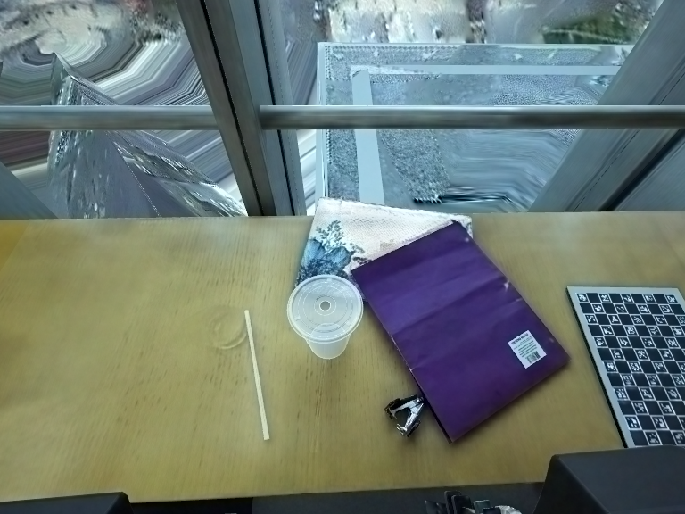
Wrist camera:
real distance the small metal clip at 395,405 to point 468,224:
37 cm
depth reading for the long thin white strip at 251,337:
56 cm
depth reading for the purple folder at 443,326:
55 cm
